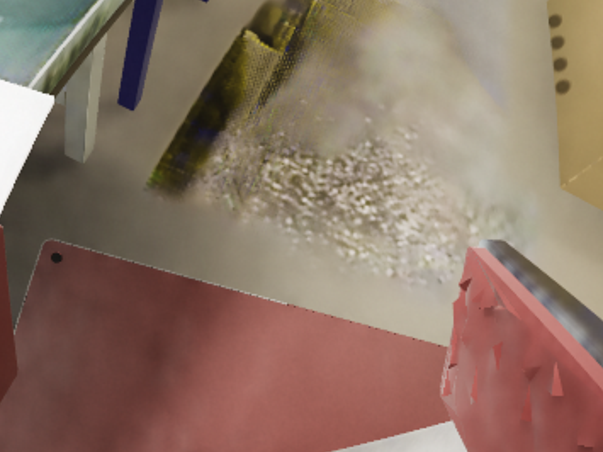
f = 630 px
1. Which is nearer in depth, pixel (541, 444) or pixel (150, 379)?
pixel (541, 444)
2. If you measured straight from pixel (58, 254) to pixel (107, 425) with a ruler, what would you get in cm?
about 19.7cm
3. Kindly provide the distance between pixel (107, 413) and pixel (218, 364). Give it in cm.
about 13.2cm
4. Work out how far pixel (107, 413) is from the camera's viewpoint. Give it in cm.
about 60.6cm
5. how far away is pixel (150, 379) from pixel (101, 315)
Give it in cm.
about 8.8cm
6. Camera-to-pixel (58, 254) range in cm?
about 65.9cm
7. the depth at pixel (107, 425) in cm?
about 60.1cm
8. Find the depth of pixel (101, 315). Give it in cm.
about 64.7cm
